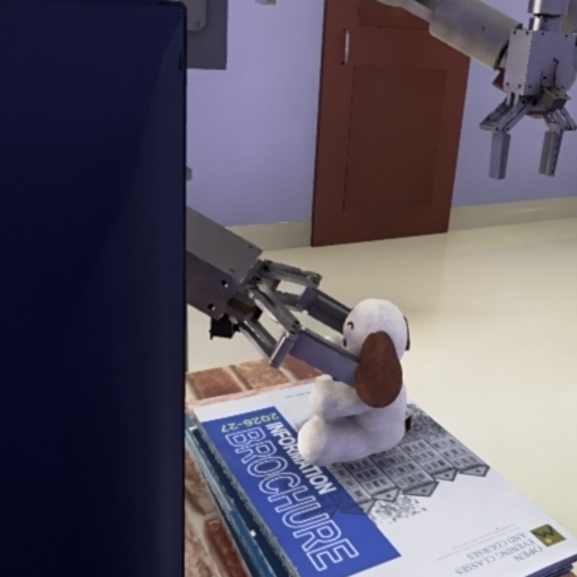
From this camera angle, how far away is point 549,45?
865mm

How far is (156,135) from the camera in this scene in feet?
1.04

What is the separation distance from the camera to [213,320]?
0.58m

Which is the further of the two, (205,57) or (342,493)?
(205,57)

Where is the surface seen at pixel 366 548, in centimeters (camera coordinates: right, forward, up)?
(5.7, 50.4, -18.9)

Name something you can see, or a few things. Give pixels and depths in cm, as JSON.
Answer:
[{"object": "dark blue booklet", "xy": [271, 560], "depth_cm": 51.1}, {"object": "brochure", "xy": [333, 555], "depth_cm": 49.8}]

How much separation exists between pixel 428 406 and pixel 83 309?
6.682ft

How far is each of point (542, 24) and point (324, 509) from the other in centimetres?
67.2

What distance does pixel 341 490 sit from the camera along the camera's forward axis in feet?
1.84

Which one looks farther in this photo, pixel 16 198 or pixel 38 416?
pixel 38 416

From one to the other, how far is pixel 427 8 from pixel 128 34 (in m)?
0.89

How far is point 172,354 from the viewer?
0.38 meters

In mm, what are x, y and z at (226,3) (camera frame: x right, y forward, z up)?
(-87, 982, 406)

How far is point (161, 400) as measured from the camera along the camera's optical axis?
0.38m

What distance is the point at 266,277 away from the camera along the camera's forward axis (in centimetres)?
59.6

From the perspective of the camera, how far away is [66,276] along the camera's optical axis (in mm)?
296

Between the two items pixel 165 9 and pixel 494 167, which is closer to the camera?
pixel 165 9

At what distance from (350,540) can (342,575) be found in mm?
34
